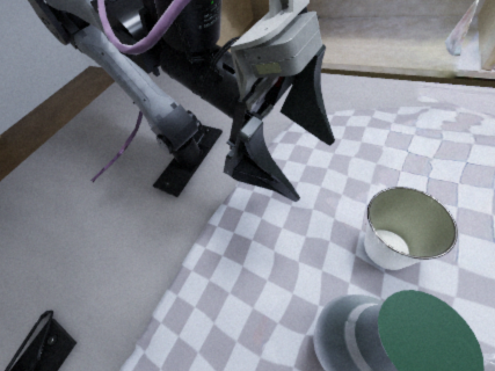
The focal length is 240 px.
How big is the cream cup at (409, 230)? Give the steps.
Physical size ≈ 8.3 cm
Edges: (396, 186), (418, 261)
Size in the image = √((418 - 396)² + (261 - 186)²) = 78 px
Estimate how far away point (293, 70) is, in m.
0.16
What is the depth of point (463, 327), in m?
0.09
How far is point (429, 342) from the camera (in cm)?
8.8
